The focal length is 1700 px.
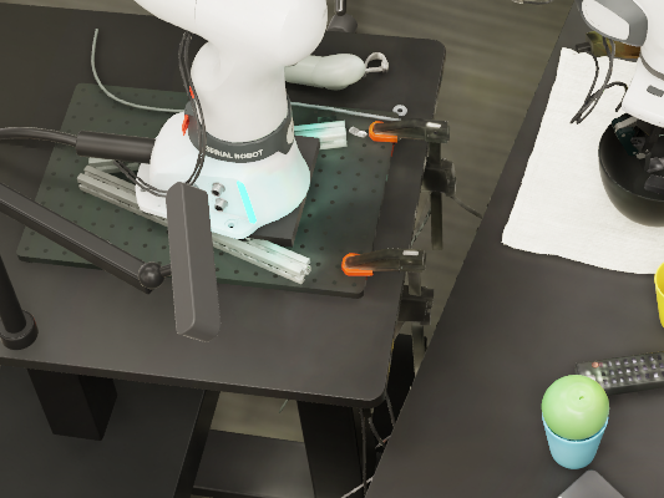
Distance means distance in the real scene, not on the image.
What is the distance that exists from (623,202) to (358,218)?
0.345 meters

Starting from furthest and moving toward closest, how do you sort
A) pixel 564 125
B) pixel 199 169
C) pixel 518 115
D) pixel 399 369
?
pixel 518 115 > pixel 399 369 > pixel 564 125 > pixel 199 169

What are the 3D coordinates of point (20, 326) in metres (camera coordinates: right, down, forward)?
(-0.383, 0.096, 2.100)

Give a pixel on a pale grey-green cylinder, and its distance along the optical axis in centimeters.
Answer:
(343, 66), 229.9 centimeters

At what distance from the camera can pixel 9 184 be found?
7.485ft

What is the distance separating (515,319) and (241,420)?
0.919m

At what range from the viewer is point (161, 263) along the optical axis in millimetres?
2171

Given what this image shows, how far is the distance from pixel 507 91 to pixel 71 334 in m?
1.512

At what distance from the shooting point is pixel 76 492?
106.84 inches

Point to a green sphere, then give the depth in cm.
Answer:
[572, 420], 194.9 cm

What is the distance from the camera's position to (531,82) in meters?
3.420

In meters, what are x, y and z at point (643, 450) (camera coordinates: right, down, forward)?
(0.377, 0.244, 2.060)

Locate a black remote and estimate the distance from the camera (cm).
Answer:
(624, 372), 210.2 cm

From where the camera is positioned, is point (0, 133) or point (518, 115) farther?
point (518, 115)

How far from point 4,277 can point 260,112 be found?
0.361 meters

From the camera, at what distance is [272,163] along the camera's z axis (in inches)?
82.64

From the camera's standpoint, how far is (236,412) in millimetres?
3004

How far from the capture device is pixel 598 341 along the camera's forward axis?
216.0cm

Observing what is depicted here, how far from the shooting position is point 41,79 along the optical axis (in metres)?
2.396

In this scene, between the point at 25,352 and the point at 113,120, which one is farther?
the point at 113,120
